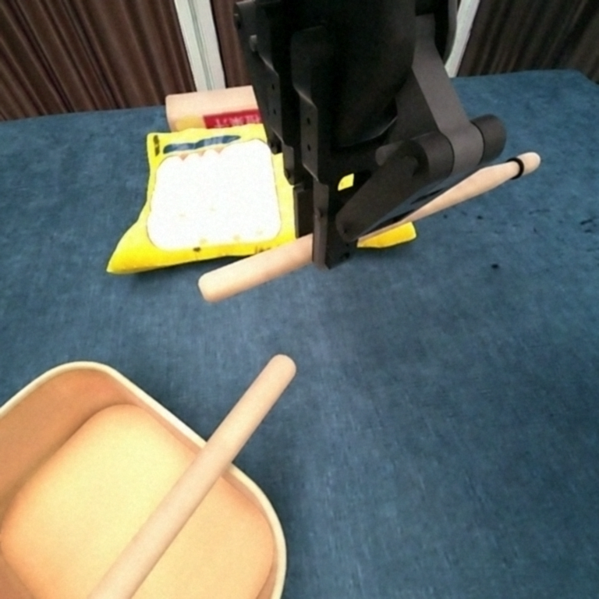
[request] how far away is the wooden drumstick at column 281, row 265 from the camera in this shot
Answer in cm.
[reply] I'd estimate 17.1 cm.
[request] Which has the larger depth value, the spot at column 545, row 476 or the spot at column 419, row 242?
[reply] The farther one is the spot at column 419, row 242.
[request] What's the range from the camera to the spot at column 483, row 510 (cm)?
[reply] Looks like 19.3 cm.
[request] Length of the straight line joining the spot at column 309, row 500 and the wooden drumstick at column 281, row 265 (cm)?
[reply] The distance is about 14.0 cm.
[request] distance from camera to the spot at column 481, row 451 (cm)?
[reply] It's roughly 21.1 cm from the lens.
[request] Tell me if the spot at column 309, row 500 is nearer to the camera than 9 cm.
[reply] nope
